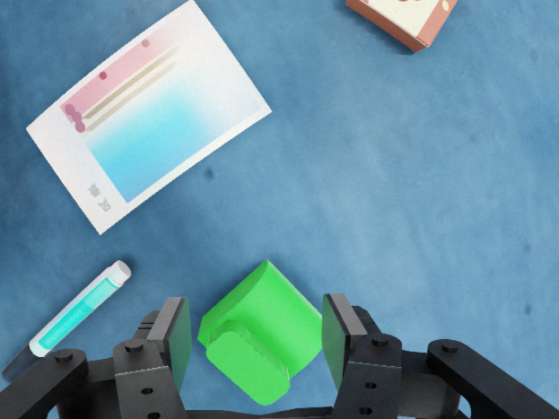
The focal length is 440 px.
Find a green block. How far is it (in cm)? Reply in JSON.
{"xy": [251, 348], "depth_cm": 26.0}
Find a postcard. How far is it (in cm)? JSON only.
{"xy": [181, 74], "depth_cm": 26.1}
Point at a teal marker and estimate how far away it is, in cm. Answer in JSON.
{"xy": [94, 298], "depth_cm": 29.1}
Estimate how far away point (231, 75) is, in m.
0.262
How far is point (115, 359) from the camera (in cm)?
10.7
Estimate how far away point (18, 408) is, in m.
0.084
